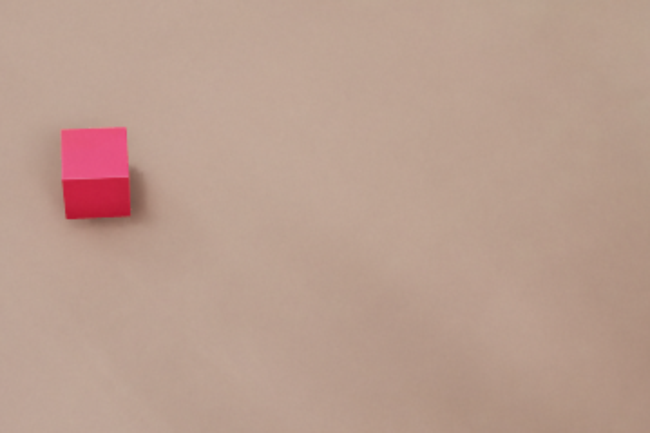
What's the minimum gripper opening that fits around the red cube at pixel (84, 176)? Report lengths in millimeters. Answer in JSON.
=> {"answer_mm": 35}
